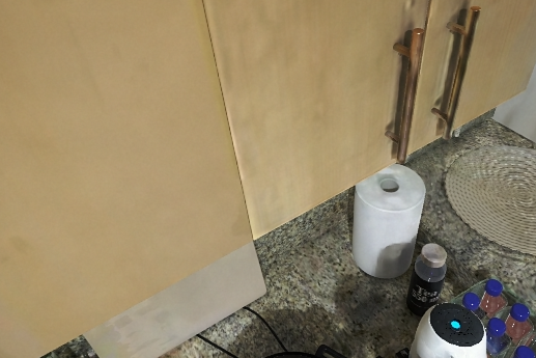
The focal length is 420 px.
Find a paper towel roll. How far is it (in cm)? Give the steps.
Position in the image: (393, 195)
Endpoints: (353, 213), (418, 226)
Apparent size = √((418 − 353)² + (226 − 213)²) = 66 px
Actual size ≈ 15.3 cm
Distance = focal length × actual size / apparent size = 420 × 15.3 / 66 = 97.4 cm
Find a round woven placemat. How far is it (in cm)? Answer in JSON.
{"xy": [514, 213], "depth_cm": 108.5}
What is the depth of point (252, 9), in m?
0.386
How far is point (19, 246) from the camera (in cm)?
40.3
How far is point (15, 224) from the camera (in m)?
0.388
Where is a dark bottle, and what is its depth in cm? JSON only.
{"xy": [426, 268], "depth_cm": 92.8}
